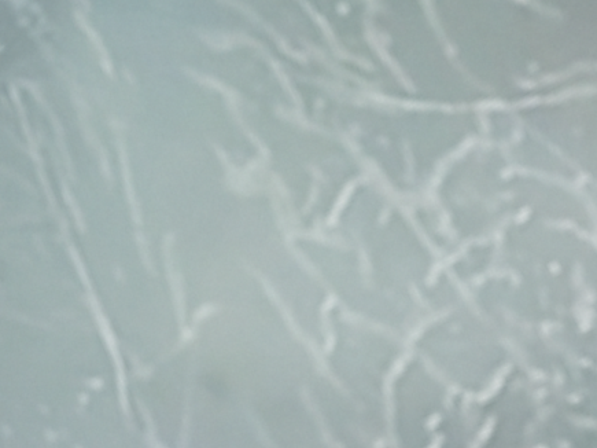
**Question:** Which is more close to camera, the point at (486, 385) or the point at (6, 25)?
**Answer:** Looks like the point at (486, 385).

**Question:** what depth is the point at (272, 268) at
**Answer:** 30 cm.

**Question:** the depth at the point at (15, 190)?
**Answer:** 33 cm.

